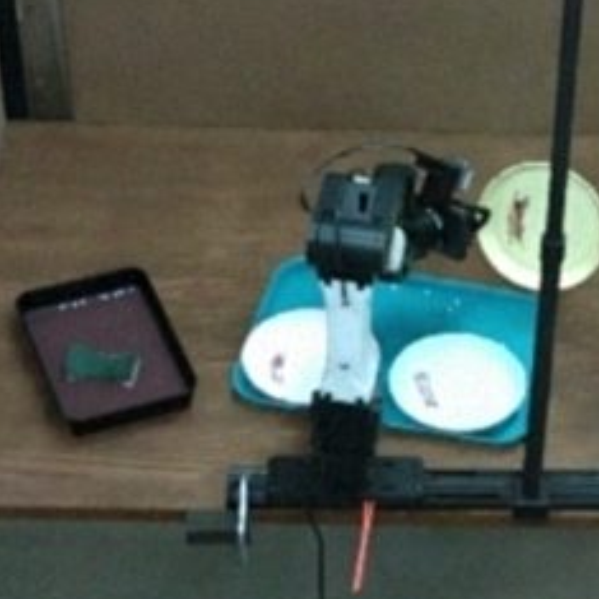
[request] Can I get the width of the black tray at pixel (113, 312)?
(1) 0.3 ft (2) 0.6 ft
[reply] 2
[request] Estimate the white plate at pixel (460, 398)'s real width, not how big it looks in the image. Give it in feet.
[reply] 0.6 ft
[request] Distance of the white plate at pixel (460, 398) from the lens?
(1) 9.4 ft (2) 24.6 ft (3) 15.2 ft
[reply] 1
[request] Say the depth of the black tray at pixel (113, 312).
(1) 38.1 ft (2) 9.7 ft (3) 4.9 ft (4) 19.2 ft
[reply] 2
